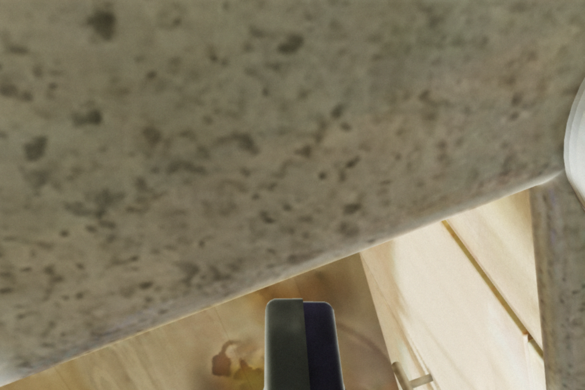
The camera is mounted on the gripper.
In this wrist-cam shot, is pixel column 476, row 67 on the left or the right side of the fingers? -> right
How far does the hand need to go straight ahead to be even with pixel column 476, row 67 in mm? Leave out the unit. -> 122
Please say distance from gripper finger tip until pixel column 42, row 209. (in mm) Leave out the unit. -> 124
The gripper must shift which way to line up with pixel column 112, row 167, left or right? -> left
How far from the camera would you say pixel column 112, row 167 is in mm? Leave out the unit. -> 234
